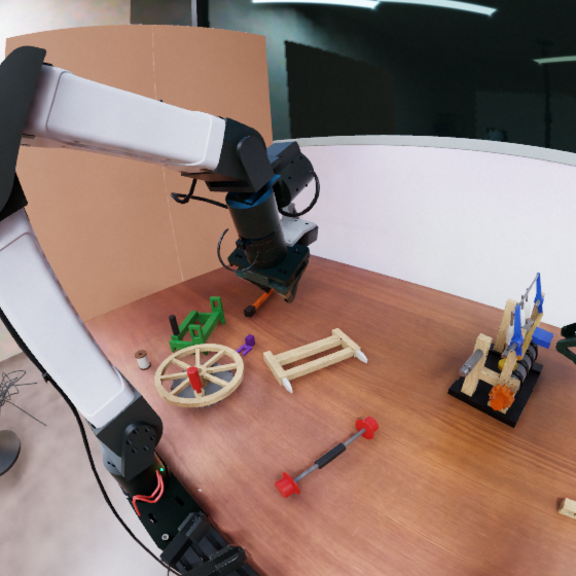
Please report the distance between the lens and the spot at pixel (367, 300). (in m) Approximately 0.751 m.
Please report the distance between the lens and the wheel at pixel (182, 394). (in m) Approximately 0.478 m.
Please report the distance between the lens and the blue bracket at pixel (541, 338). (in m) Approximately 0.347 m.
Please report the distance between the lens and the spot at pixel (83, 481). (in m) Approximately 0.974 m.
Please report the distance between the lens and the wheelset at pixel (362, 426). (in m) Approximately 0.392 m.
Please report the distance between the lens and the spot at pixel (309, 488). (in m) Approximately 0.336 m.
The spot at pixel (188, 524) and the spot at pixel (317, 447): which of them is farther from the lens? The spot at pixel (317, 447), by depth.
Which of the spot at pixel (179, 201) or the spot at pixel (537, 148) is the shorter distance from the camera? That would be the spot at pixel (179, 201).
